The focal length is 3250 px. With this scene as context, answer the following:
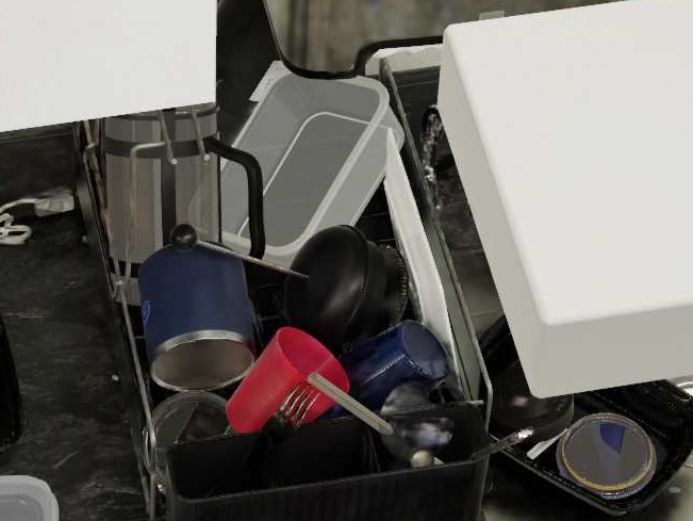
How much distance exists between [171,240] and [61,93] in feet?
0.826

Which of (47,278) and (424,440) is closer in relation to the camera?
(424,440)

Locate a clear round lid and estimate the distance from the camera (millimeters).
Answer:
[596, 448], 3004 millimeters

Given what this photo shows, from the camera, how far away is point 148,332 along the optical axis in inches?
105.10

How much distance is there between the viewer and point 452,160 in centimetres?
304.5

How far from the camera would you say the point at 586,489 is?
293.5cm

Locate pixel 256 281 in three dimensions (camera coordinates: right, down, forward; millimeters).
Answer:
(-81, 19, 2924)

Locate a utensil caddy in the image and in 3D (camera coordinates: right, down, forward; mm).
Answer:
(332, 474), at (-11, 178, 2699)

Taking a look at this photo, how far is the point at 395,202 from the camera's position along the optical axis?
8.930 feet

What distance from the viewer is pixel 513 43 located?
1148 millimetres

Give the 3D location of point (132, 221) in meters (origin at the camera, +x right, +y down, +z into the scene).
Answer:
(-0.174, -0.032, 2.644)

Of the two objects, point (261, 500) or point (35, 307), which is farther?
point (35, 307)

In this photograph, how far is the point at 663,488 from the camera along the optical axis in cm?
293.5

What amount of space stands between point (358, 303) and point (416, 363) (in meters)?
0.073

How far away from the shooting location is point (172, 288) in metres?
2.662

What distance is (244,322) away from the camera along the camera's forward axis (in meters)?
2.665

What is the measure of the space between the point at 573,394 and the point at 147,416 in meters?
0.565

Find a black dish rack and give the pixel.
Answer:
(136, 392)

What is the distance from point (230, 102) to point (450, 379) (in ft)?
1.023

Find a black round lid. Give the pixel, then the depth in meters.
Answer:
(320, 294), 2.692 meters

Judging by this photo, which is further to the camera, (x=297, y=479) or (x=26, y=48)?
(x=297, y=479)
